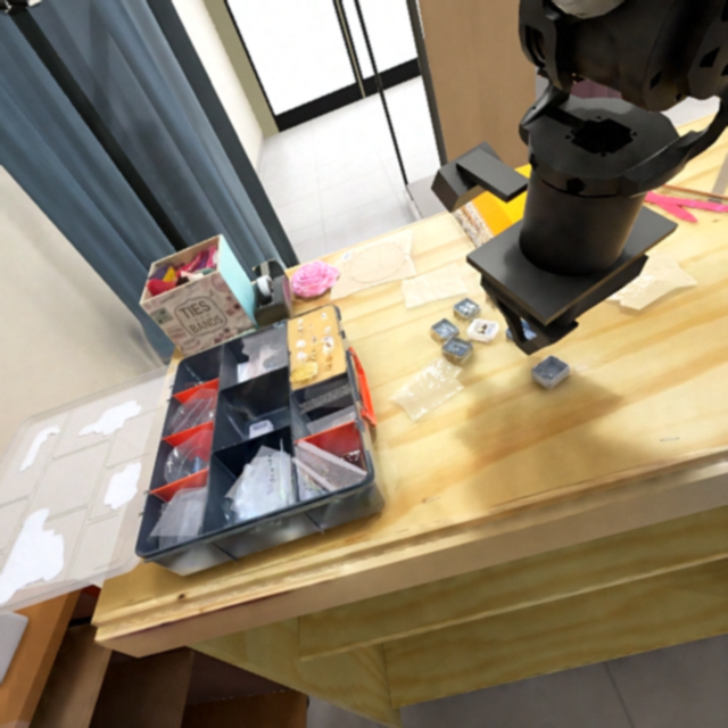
From where this photo was taken, how far away is the plastic bag at 438,382? No need to be exact. Tell me briefly. The plastic bag at 438,382 sits 39 centimeters from the camera.
What's the z-distance of the spot at 150,143 from the camera? No need to be exact. Answer in a sentence. In this image, the depth of the spot at 150,143 is roughly 120 centimeters.
From the camera, how far is the earring box at 553,377? No need to be exact. Answer in a sentence. The distance from the camera to the earring box at 553,377 is 36 centimeters.
Need the closer of the spot at 211,141 and the spot at 586,11 to the camera. Answer in a sentence. Depth-wise, of the spot at 211,141 and the spot at 586,11, the nearer is the spot at 586,11.
